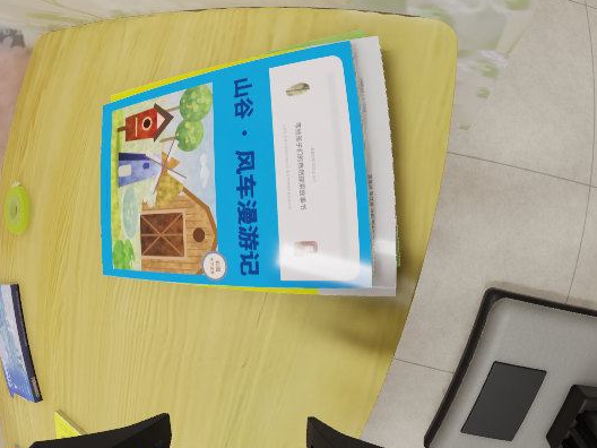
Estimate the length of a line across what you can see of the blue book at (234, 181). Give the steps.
Physical size ≈ 15.2 cm
Edges: (229, 66), (239, 286)
Apparent size = sqrt((239 - 229)^2 + (286 - 66)^2) = 220 px
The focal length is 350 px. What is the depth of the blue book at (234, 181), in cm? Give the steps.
Distance = focal length * physical size / apparent size = 350 * 15.2 / 220 = 24.2 cm
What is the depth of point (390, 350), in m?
0.220
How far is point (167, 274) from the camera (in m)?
0.249
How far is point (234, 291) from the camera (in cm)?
27.4
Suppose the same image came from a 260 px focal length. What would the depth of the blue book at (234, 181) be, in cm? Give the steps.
Distance = focal length * physical size / apparent size = 260 * 15.2 / 220 = 18.0 cm
